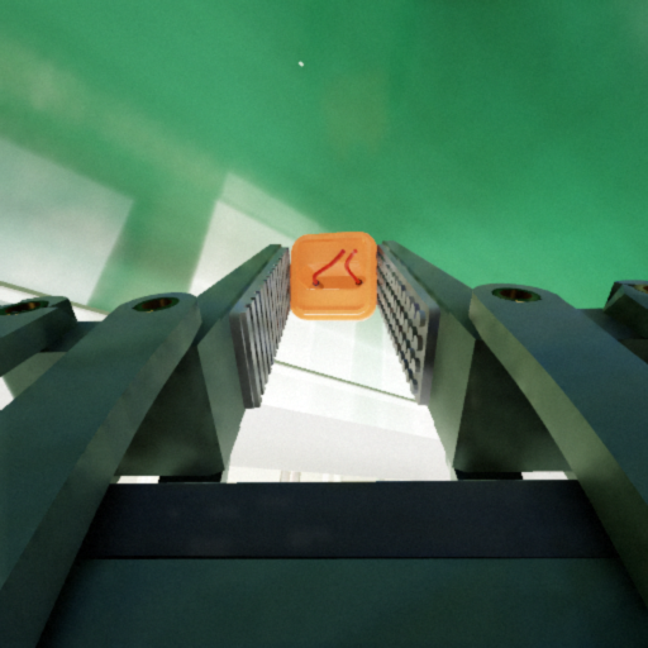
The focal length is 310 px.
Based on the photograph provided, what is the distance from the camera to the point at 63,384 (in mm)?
27

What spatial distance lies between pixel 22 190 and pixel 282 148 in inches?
6.19

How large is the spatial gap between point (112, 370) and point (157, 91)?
135mm

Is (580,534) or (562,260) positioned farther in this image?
(562,260)

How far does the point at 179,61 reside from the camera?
10.7cm

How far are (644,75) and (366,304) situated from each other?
0.112 m

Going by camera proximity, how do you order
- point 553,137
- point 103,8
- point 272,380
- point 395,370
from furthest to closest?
1. point 272,380
2. point 395,370
3. point 553,137
4. point 103,8

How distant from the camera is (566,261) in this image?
181 mm

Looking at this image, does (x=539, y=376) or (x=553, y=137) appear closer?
(x=539, y=376)

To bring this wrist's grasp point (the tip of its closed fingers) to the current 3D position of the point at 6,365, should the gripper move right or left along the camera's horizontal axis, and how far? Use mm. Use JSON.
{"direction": "left", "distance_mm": 41}

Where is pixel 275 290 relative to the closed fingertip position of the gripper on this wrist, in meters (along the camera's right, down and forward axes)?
(-0.017, 0.010, -0.033)

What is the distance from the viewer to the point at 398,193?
149 mm

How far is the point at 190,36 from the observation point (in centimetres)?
10.0

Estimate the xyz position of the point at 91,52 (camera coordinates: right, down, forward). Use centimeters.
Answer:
(-8.0, -9.4, 10.8)

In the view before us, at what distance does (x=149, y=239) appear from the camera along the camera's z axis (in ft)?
0.673

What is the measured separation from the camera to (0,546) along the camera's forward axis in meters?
0.015

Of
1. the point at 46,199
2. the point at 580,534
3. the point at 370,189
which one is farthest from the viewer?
the point at 46,199

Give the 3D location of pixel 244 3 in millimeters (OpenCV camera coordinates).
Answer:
(-23, -94, 92)

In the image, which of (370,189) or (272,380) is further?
(272,380)

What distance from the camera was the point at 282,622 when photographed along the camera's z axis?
0.60 inches

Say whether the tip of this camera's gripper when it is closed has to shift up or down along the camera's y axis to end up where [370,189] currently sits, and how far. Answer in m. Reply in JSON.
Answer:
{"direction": "up", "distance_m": 0.046}

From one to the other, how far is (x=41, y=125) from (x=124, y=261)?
109mm

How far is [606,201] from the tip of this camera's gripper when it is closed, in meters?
0.132

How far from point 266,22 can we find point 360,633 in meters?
0.135

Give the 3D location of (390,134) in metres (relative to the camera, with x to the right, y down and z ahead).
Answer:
(0.026, -0.075, 0.123)

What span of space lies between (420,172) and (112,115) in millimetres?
132

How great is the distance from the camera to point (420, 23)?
9.2cm
